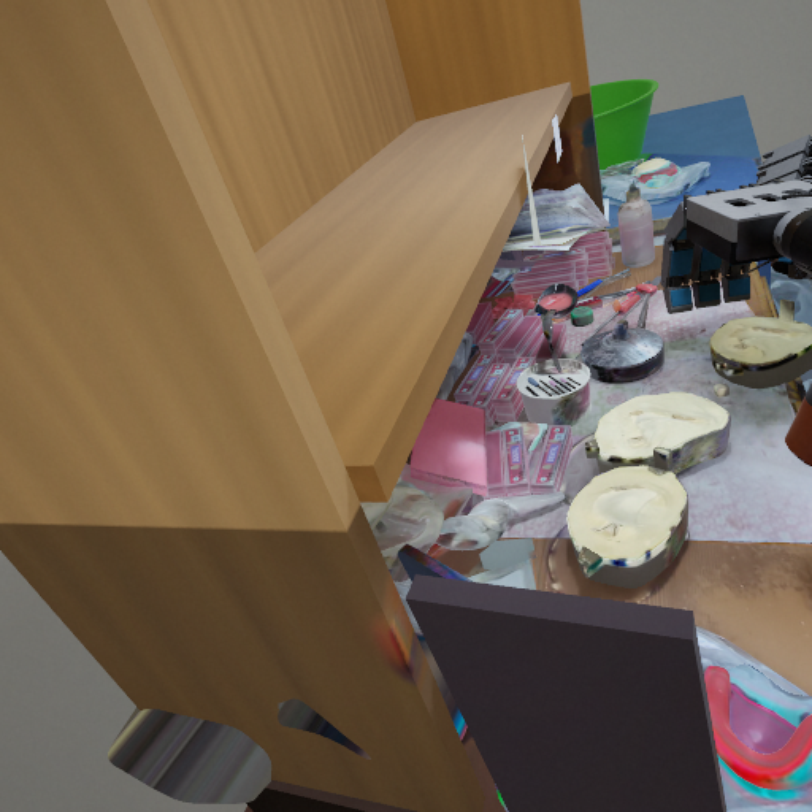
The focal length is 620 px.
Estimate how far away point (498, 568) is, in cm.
53.7
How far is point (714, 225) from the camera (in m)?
0.535
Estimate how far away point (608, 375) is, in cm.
71.6
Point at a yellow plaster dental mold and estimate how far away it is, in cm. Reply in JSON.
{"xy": [789, 344], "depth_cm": 63.2}
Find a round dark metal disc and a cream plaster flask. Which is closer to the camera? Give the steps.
Round dark metal disc: pixel (635, 362), depth ≈ 70.2 cm
Cream plaster flask: pixel (651, 503), depth ≈ 50.6 cm
Depths: 50.6 < 70.2
Closer: cream plaster flask
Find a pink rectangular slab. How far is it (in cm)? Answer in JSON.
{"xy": [452, 459], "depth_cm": 60.1}
